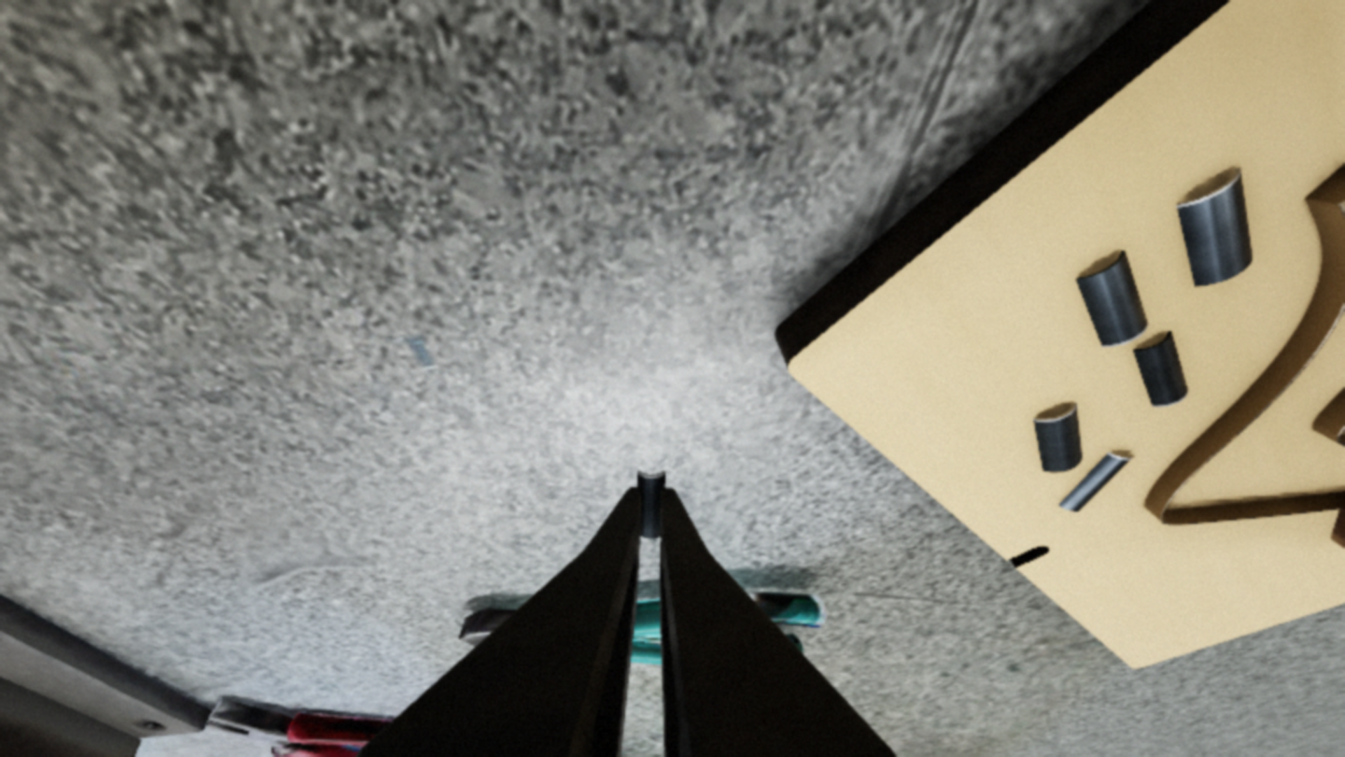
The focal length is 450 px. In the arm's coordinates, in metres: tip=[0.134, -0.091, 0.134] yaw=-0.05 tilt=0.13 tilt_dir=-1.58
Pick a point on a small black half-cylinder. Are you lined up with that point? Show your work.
Small black half-cylinder: pixel (1156, 381)
Spot straight below the gripper: (654, 412)
Gap right in the image ≈ 0.131 m
Gap up in the image ≈ 0.031 m
Image right, in the arm's axes = (cos(yaw), sin(yaw)) = (cos(-0.05), sin(-0.05)) = (0.999, -0.050)
Image up, in the arm's axes = (-sin(yaw), cos(yaw)) = (0.050, 0.999)
Move = gap right · image right + gap up · image up = 0.131 · (0.999, -0.050) + 0.031 · (0.050, 0.999) = (0.132, 0.024) m
Goal = tip + move = (0.134, -0.091) + (0.132, 0.024) = (0.266, -0.067) m
Distance to move = √(0.132² + 0.024²) = 0.134 m
Lined up (within 0.02 m)? 0.134 ≥ 0.02, so no
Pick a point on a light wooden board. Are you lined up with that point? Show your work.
Light wooden board: pixel (1256, 360)
Spot straight below the gripper: (654, 412)
Gap right in the image ≈ 0.156 m
Gap up in the image ≈ 0.036 m
Image right, in the arm's axes = (cos(yaw), sin(yaw)) = (cos(-0.05), sin(-0.05)) = (0.999, -0.050)
Image up, in the arm's axes = (-sin(yaw), cos(yaw)) = (0.050, 0.999)
Move = gap right · image right + gap up · image up = 0.156 · (0.999, -0.050) + 0.036 · (0.050, 0.999) = (0.158, 0.028) m
Goal = tip + move = (0.134, -0.091) + (0.158, 0.028) = (0.292, -0.063) m
Distance to move = √(0.158² + 0.028²) = 0.160 m
Lined up (within 0.02 m)? 0.160 ≥ 0.02, so no
